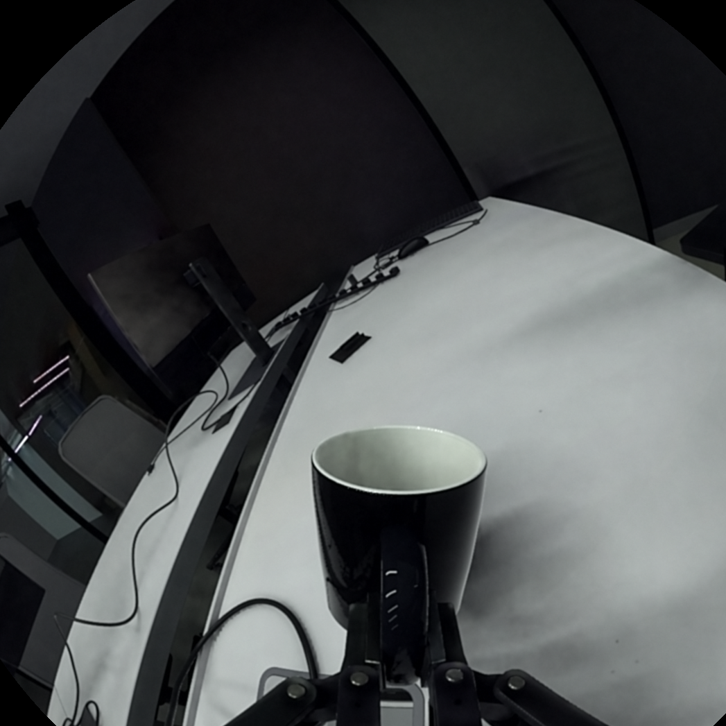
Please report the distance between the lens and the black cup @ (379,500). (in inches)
4.2 inches.

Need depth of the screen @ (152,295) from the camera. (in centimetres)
65.2 centimetres.

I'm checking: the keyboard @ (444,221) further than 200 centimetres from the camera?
No.

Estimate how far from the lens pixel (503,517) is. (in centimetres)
19.8 centimetres.

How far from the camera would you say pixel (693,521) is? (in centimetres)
10.1 centimetres.

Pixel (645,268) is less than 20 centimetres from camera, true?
No.

